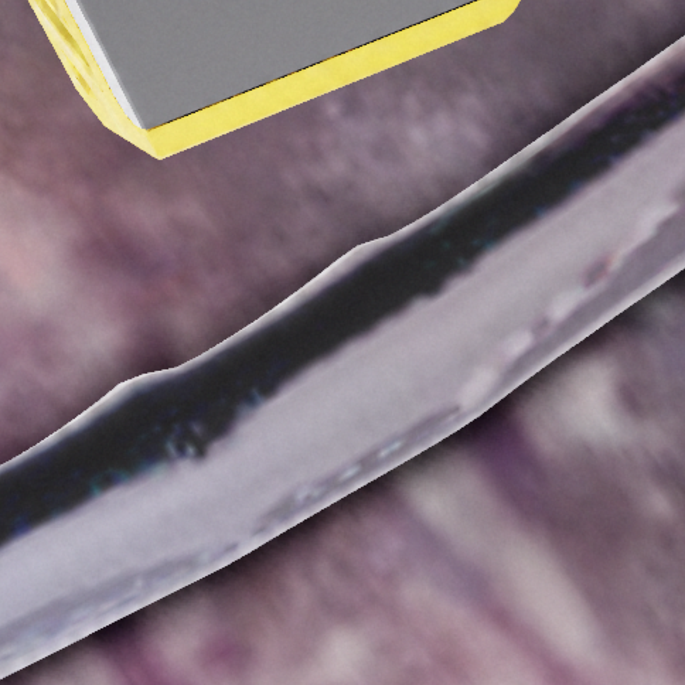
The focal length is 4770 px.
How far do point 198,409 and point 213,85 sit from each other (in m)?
0.124

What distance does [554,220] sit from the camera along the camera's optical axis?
0.496 meters

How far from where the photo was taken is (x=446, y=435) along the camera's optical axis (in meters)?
0.499

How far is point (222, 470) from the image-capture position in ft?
1.598

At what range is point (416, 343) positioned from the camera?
19.37 inches

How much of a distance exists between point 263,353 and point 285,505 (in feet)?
0.052

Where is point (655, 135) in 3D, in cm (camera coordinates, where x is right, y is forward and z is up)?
(3.3, 50.0, 2.2)

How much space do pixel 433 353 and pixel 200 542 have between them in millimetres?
31

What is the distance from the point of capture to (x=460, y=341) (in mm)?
493

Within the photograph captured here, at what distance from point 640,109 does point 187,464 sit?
0.062 m

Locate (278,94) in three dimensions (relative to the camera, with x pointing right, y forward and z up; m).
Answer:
(-0.005, 0.374, 0.019)

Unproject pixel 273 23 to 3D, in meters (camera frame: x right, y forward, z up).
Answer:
(-0.005, 0.366, 0.024)

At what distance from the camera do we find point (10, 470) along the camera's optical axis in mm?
488

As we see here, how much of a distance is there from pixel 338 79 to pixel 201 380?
0.387ft

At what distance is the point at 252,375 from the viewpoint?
49.0 cm

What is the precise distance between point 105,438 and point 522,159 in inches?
2.13

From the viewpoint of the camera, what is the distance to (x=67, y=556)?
19.03 inches

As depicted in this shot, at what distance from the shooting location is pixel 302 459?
49.0 cm
